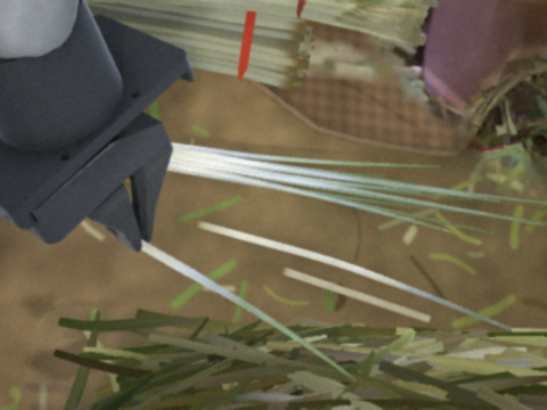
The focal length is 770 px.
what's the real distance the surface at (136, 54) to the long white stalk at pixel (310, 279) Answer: About 21.0 cm.
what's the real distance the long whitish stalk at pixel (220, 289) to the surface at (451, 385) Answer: About 11.4 cm.
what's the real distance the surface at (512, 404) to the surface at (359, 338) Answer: About 12.0 cm.
